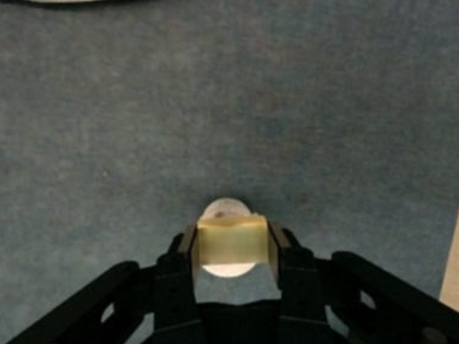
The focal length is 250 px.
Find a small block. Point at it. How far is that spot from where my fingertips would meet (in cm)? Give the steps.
Where the fingertips would meet: at (233, 243), depth ≈ 14.8 cm
Small block: at (233, 242), depth ≈ 14.3 cm
Forward = object depth - fingertip depth = 14.3 - 14.8 = -0.5 cm
Right of the fingertips ≈ 0.0 cm
Down from the fingertips ≈ -0.1 cm
Distance = √(forward² + right² + down²) = √((-0.5)² + 0.0² + (-0.1)²) = 0.5 cm
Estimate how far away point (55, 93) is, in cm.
21.6
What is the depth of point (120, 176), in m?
0.225
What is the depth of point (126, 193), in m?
0.227
